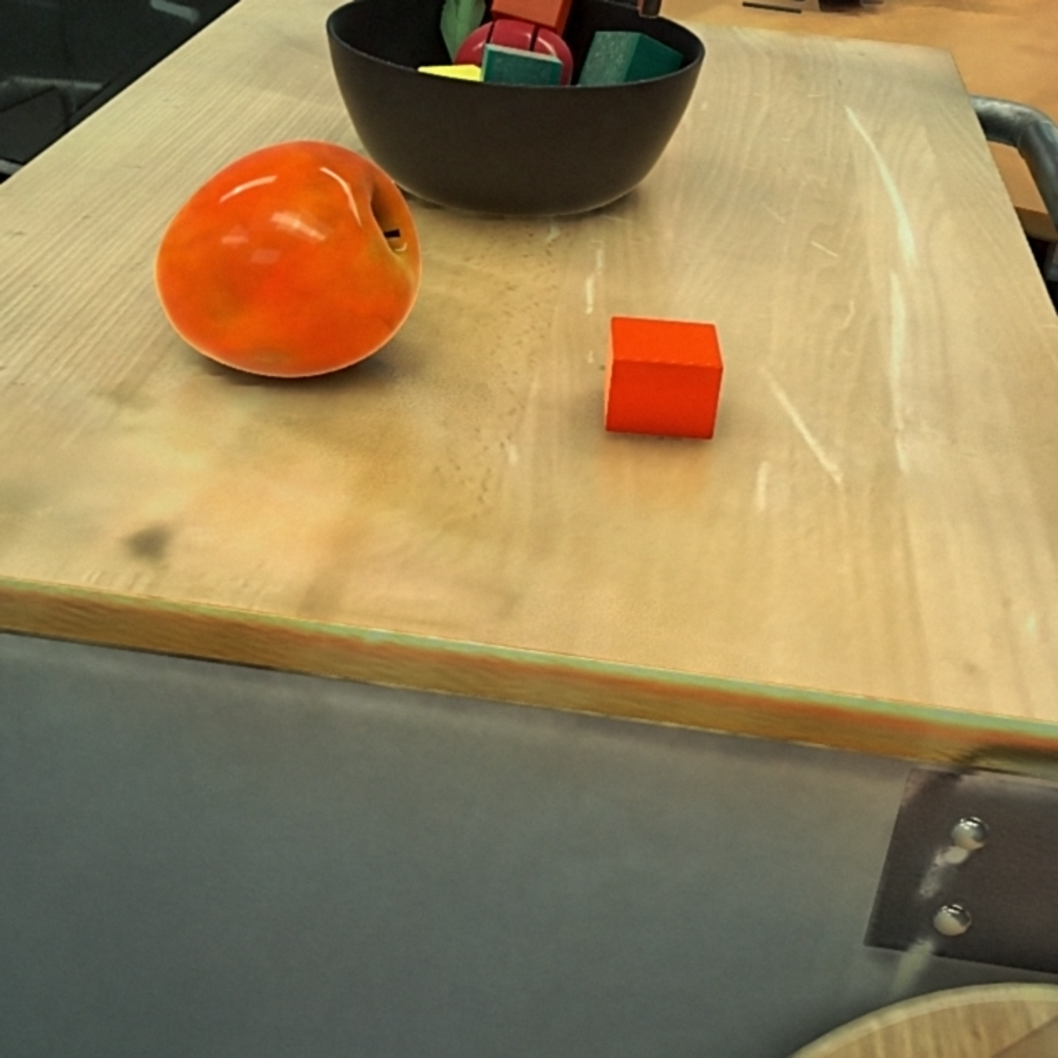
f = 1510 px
Tell me the width of the red apple in the real world. Around 8.9 cm.
What's the z-distance of the red apple from the camera? Around 47.8 cm.
Q: distance between the red apple at (318, 247) and the red block at (660, 398)? Around 12.0 cm.
